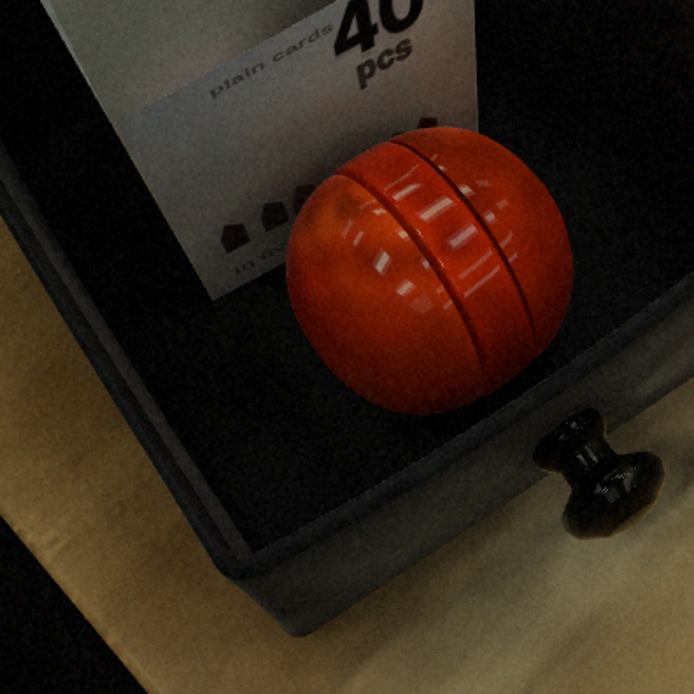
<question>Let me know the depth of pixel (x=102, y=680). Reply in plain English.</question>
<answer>The depth is 940 millimetres.</answer>
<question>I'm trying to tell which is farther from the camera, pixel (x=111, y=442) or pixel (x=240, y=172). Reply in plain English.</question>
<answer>It would be pixel (x=111, y=442).</answer>
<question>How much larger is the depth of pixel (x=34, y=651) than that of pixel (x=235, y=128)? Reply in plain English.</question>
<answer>Pixel (x=34, y=651) sits 760 millimetres further back.</answer>
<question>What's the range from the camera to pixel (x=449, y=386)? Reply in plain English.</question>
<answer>Around 196 millimetres.</answer>
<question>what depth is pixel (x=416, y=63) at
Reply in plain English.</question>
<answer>It's 213 millimetres away.</answer>
